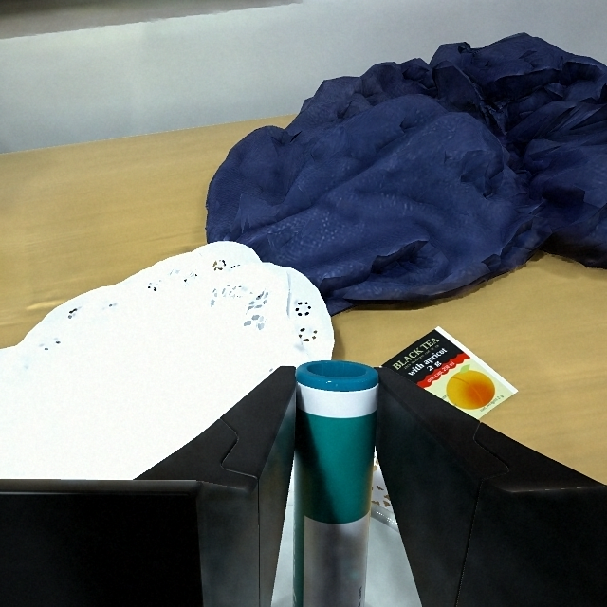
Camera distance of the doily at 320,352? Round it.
About 25 centimetres.

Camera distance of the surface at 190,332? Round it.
About 29 centimetres.

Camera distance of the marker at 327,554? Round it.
About 9 centimetres.

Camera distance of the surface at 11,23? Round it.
About 53 centimetres.

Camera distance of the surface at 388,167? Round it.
About 32 centimetres.

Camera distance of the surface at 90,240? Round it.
About 41 centimetres.

